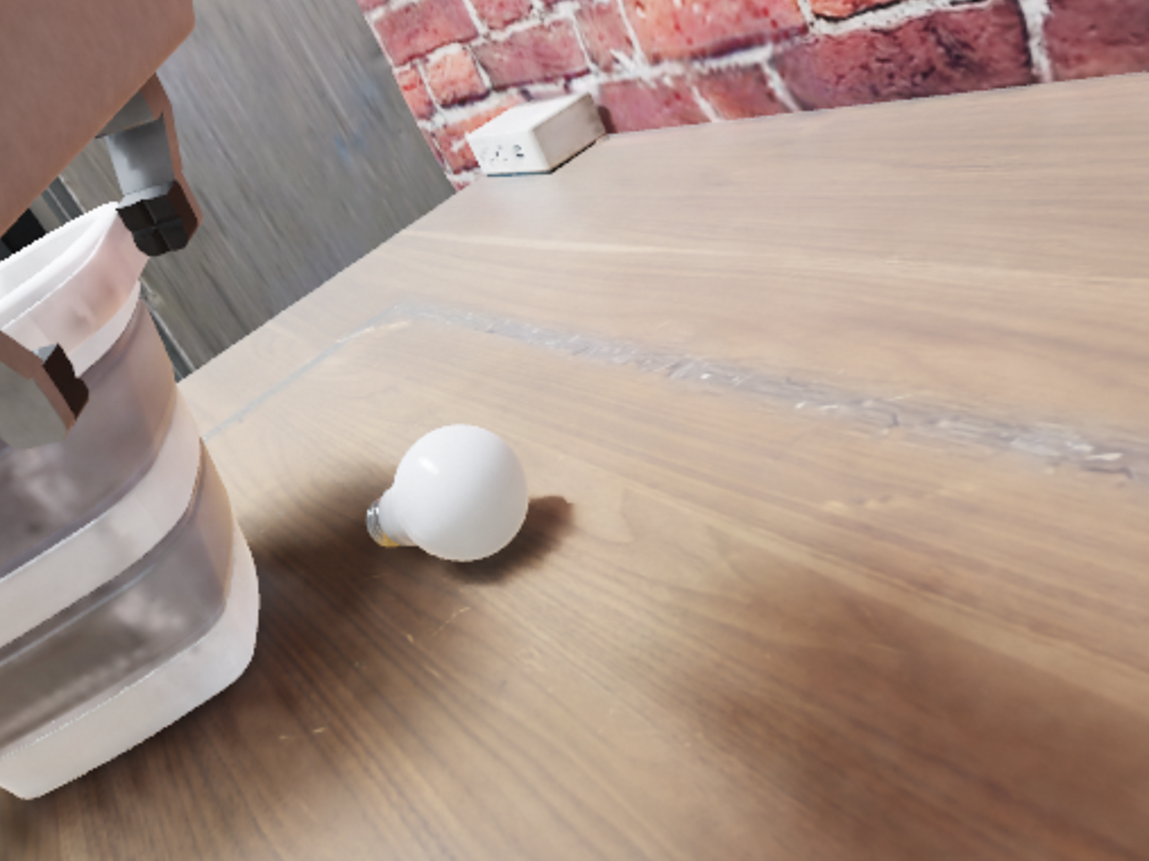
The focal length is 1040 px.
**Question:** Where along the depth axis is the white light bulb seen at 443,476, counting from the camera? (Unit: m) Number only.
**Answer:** 0.432

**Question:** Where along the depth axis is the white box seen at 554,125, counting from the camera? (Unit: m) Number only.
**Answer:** 0.951

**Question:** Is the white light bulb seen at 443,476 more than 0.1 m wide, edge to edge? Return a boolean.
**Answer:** false

